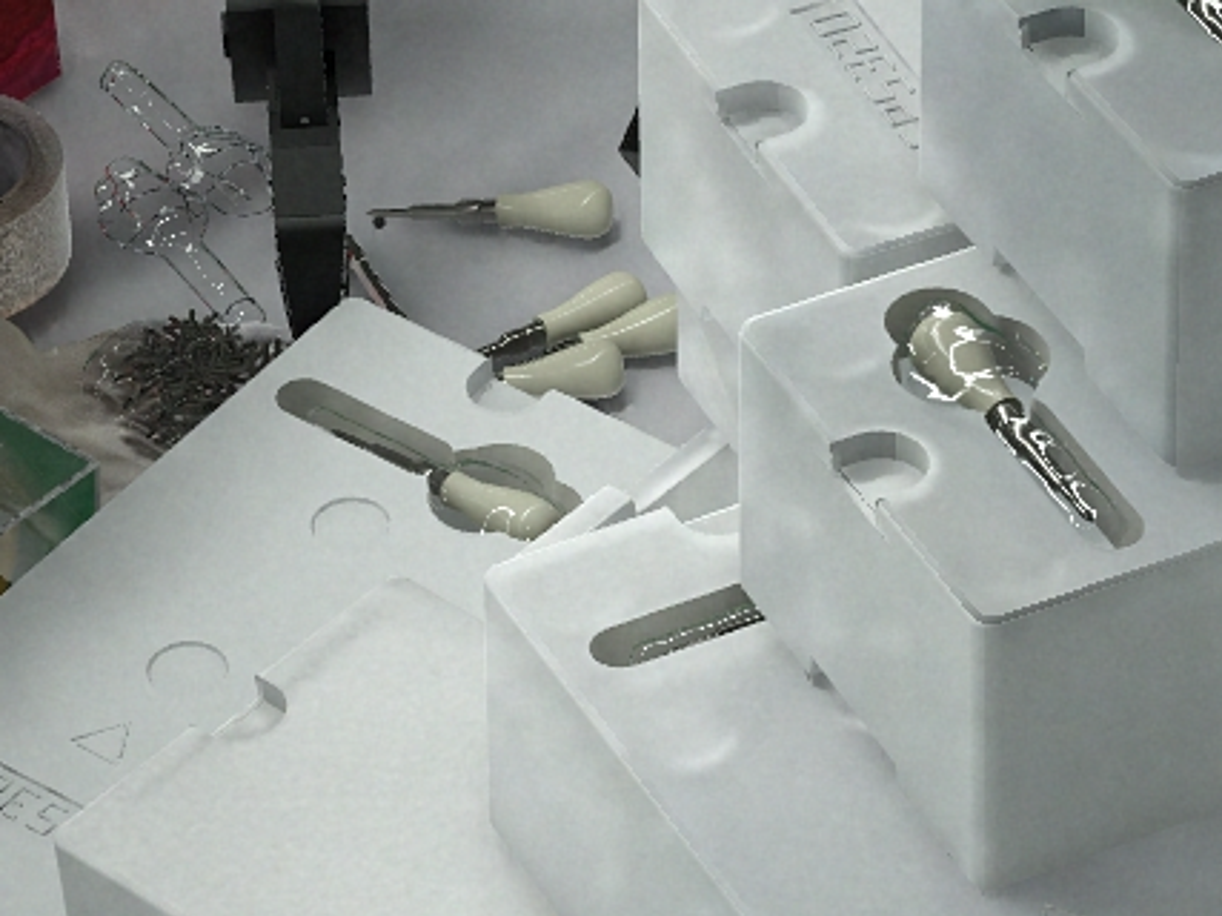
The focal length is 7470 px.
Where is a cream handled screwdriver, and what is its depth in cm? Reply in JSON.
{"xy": [585, 213], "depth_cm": 304.6}
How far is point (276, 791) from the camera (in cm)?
247.4
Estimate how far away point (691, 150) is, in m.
2.446
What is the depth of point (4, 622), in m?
2.702
